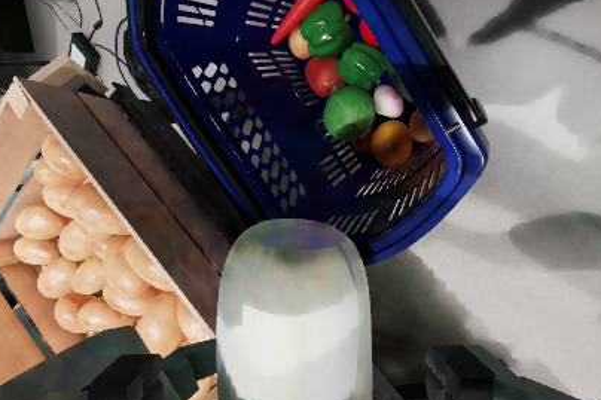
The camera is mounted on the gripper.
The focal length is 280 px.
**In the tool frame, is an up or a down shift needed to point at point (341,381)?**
down

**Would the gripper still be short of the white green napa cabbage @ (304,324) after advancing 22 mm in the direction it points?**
No.

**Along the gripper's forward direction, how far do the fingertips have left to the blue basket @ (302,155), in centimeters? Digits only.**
43.3

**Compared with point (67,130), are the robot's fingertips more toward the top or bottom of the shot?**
Bottom.

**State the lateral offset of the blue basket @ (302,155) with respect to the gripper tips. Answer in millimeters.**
right 12

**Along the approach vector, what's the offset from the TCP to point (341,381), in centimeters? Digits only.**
1.8

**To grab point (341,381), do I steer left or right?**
right

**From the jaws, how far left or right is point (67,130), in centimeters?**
left 26.8

